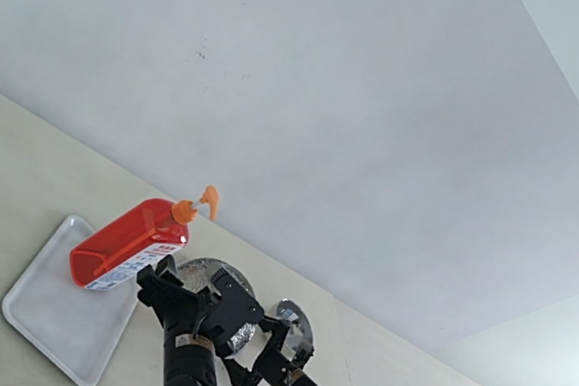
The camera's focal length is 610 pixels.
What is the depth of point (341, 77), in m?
1.124
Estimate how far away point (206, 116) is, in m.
1.168
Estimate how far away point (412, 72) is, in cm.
112.9
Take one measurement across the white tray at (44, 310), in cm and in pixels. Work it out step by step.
Real size ~ 19.2 cm
Edges: (31, 263), (121, 333)
Size in pixels = sqrt((121 - 31)**2 + (333 - 263)**2) = 114 px
